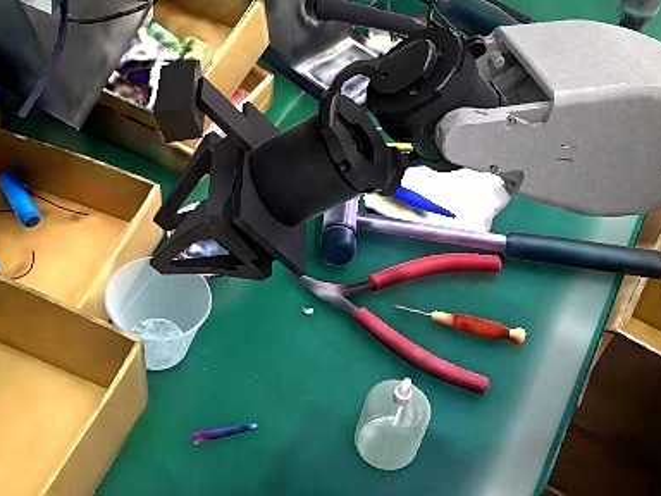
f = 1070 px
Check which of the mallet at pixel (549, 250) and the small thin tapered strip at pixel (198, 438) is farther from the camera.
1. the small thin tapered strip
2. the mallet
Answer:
2
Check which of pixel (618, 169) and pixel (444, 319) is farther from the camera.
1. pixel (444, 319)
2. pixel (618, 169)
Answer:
1
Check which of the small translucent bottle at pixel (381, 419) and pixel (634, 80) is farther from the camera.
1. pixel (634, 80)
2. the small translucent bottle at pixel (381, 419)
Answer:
2
